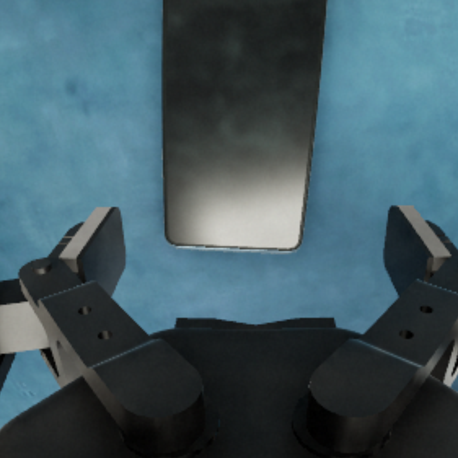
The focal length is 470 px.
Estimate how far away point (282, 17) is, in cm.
19.2
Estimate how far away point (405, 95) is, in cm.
21.5
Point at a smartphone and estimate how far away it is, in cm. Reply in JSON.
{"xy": [235, 160], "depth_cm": 22.2}
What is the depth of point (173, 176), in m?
0.23
